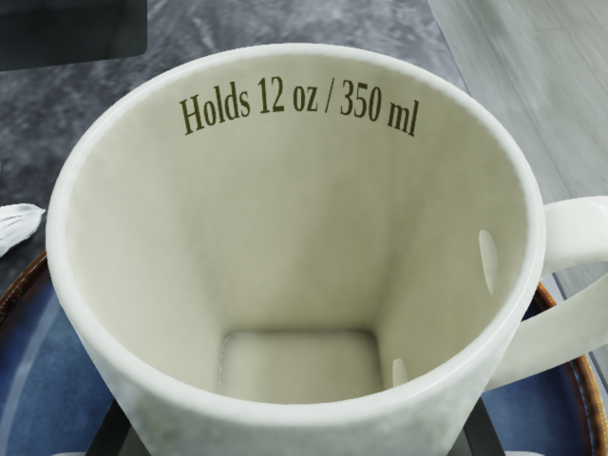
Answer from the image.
### please estimate depth for the cream mug seen at (261,307)
Measure in inches. No need to be exact.
8

### Estimate the distance between the camera and the spot at (542,120). Measure in inches. No need to be exact.
60

### I'm wondering how far the cream mug seen at (261,307) is from the spot at (432,62). Measure in inches. No need to be exact.
8

